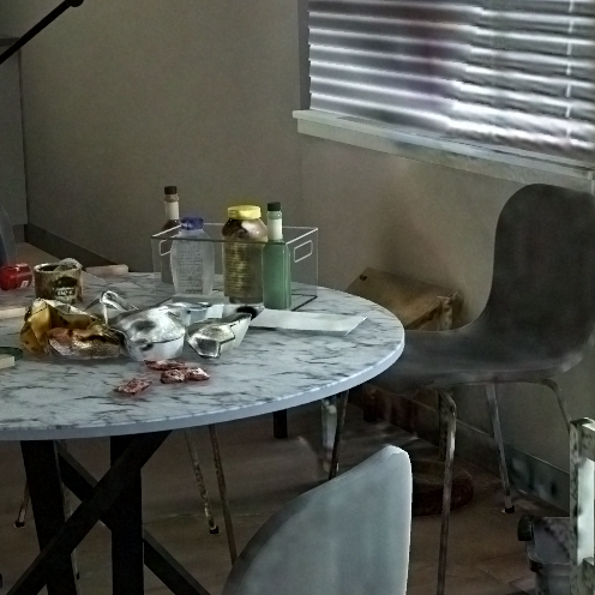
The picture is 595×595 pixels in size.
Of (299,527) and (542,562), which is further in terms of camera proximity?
(542,562)

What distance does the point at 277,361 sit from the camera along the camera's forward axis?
2723 millimetres

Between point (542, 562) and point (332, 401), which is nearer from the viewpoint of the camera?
point (542, 562)

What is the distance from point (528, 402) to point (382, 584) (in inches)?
91.51

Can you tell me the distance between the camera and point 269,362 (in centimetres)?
271.7

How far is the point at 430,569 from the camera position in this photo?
393.5 centimetres

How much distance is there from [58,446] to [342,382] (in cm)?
63.5

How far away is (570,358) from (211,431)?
771mm

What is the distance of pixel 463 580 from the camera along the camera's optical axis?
3867mm

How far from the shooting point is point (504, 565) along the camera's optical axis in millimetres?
3922

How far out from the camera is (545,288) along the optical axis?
3.998m

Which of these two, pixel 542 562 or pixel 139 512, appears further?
pixel 542 562

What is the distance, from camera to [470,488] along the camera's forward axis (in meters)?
4.358

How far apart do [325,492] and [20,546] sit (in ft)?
7.564

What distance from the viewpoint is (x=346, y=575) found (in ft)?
6.642

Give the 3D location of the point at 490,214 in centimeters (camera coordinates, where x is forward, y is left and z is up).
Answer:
(445.2, -47.3, 20.5)

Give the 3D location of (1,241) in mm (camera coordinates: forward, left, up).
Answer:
(3749, 613, 116)
